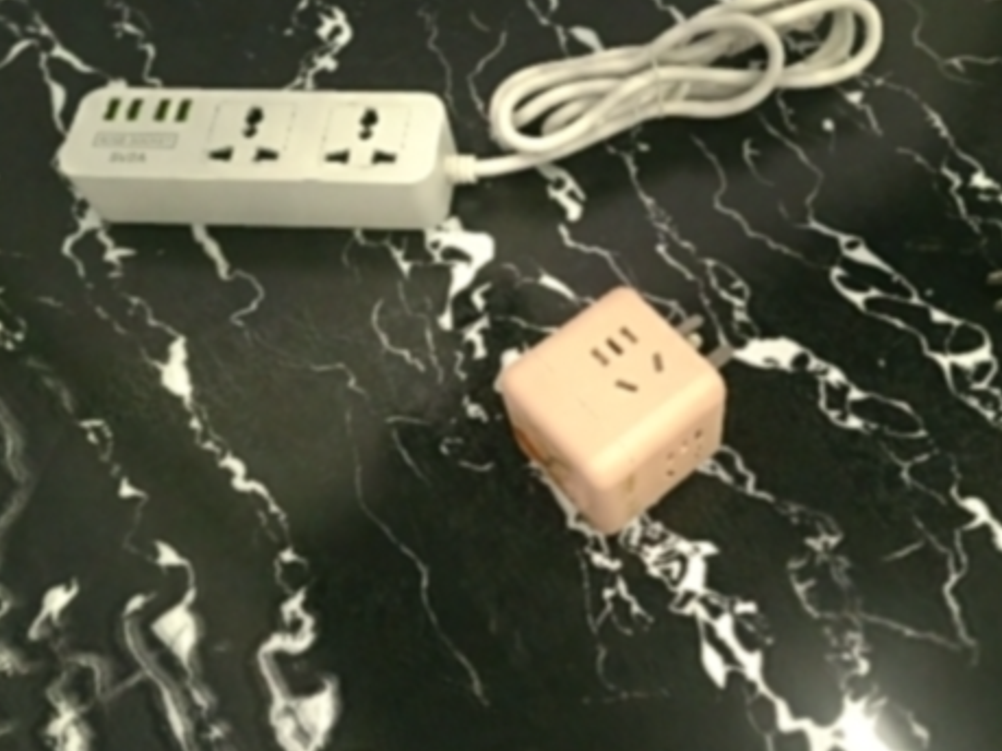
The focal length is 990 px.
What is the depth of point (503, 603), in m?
0.35
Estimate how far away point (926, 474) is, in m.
0.37
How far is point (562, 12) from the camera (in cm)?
48.1
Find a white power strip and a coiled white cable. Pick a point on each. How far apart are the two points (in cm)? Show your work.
White power strip: at (186, 149), depth ~ 41.1 cm
Coiled white cable: at (767, 1), depth ~ 41.9 cm
Difference in the image plane ~ 25.2 cm
Depth difference = 41.9 - 41.1 = 0.8 cm
Straight-line distance = sqrt(difference in the image plane**2 + depth difference**2) = sqrt(25.2**2 + 0.8**2) = 25.2 cm
